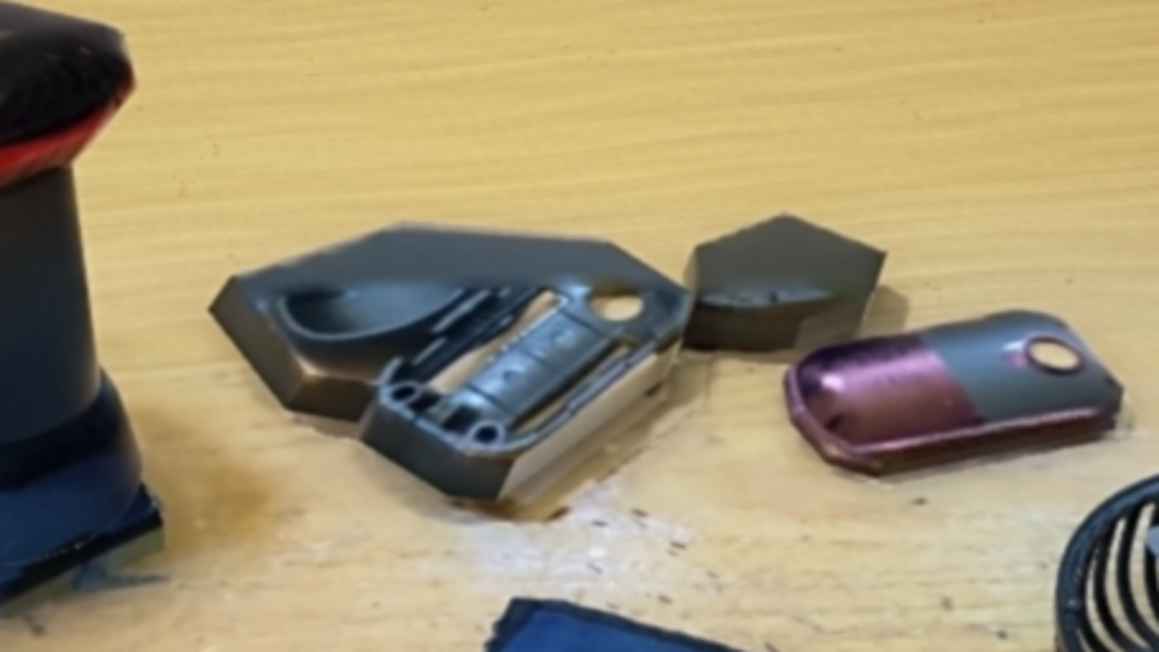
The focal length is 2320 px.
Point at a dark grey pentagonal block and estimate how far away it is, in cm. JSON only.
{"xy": [808, 301], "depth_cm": 47.5}
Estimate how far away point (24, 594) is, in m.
0.428
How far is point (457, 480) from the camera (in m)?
0.447
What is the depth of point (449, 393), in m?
0.452
